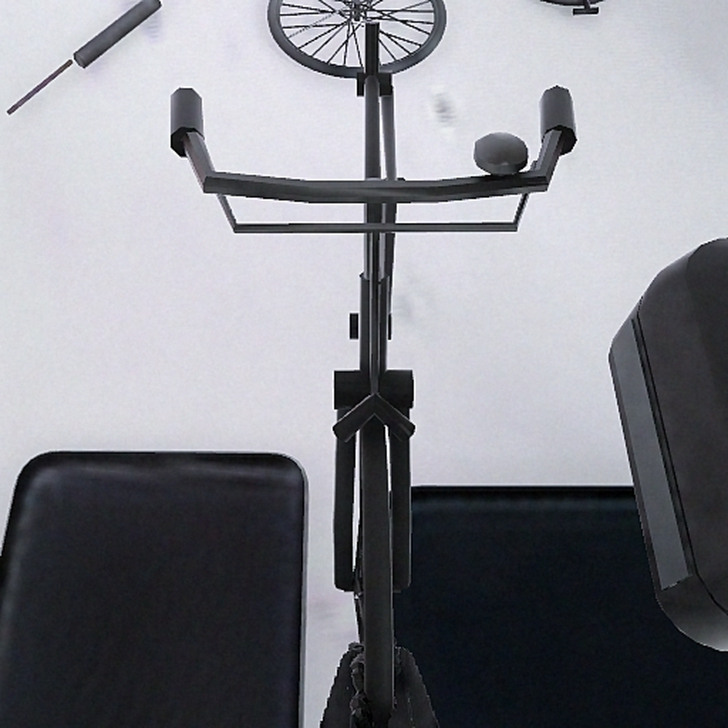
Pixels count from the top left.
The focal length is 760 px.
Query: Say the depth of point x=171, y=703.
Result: I'd estimate 17.1 cm.
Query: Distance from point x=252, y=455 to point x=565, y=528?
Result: roughly 8.1 cm
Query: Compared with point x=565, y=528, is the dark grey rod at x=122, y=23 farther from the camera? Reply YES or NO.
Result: YES
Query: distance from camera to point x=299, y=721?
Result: 17.0 cm.
